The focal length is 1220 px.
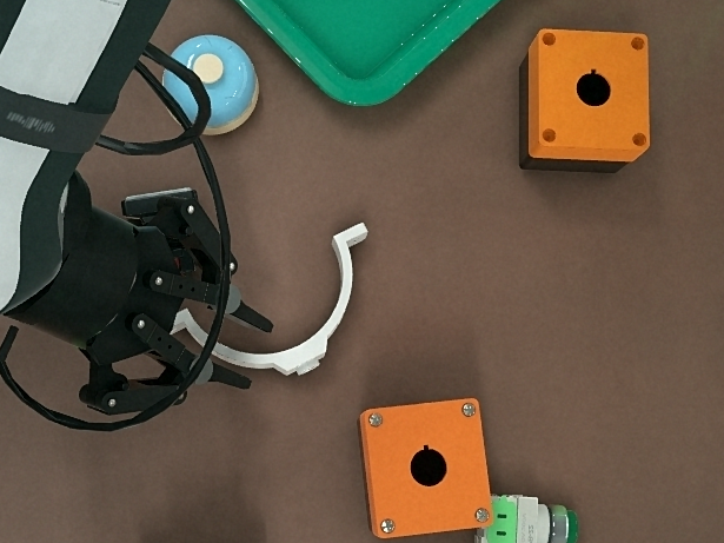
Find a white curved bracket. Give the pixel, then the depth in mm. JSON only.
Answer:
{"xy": [305, 352], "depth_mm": 784}

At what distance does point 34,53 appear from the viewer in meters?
0.393

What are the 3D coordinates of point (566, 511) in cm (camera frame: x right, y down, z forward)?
(13.2, 15.4, 78.6)

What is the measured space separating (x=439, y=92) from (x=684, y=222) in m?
0.192

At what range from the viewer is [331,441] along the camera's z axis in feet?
2.631

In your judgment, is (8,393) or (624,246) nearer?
(8,393)

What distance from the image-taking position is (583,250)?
83.9 centimetres

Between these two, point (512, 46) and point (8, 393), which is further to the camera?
point (512, 46)

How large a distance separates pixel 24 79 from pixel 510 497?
18.86 inches

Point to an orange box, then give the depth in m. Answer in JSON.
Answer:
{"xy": [416, 494], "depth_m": 0.734}

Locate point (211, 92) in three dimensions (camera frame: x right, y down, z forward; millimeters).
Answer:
(-98, -117, 797)

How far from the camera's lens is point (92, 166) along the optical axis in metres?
0.820

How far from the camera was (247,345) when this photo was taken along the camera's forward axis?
808mm

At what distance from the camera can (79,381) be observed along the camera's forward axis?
2.606 feet

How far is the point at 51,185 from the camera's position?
44.4 centimetres

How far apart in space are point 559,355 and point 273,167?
0.231m

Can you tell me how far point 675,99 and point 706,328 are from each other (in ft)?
0.533

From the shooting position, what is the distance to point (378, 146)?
83.9 centimetres

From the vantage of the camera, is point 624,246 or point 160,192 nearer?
point 160,192
